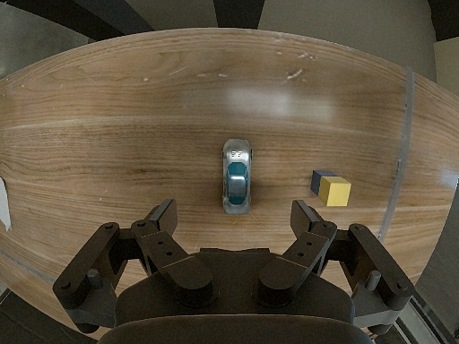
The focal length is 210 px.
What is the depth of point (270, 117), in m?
0.225
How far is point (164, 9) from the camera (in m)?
0.902
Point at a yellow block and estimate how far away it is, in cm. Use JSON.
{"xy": [333, 186], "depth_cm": 19.0}
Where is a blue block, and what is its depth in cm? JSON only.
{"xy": [316, 185], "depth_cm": 22.6}
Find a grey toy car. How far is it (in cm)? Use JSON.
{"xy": [237, 153], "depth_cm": 22.3}
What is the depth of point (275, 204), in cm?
25.2
